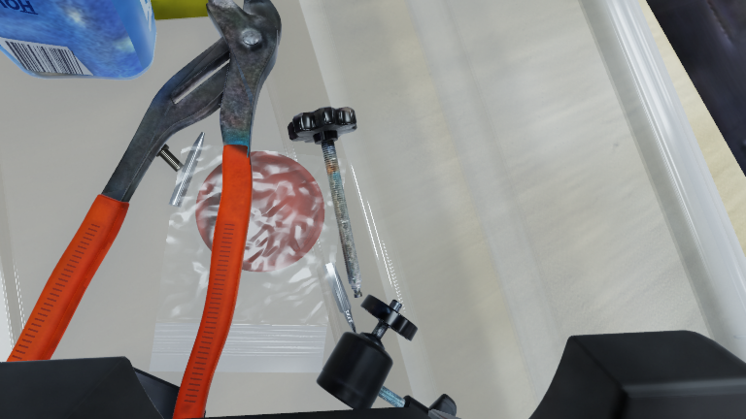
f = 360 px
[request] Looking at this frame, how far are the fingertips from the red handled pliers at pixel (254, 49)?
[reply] The red handled pliers at pixel (254, 49) sits 7.2 in from the gripper's fingertips.
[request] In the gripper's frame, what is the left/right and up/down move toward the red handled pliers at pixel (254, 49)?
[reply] In the tool frame, pointing the fingers straight at the red handled pliers at pixel (254, 49) calls for a shift of 2.1 in left and 5.7 in up.
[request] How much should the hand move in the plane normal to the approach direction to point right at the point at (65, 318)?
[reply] The alignment correction needed for the point at (65, 318) in the gripper's frame is 4.6 in left and 1.6 in up.
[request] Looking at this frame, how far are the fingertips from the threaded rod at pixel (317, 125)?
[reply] The threaded rod at pixel (317, 125) sits 5.2 in from the gripper's fingertips.
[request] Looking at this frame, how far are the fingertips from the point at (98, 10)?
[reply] The point at (98, 10) sits 7.3 in from the gripper's fingertips.
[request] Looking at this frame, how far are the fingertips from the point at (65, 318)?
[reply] The point at (65, 318) sits 4.9 in from the gripper's fingertips.
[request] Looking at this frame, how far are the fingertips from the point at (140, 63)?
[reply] The point at (140, 63) sits 7.5 in from the gripper's fingertips.
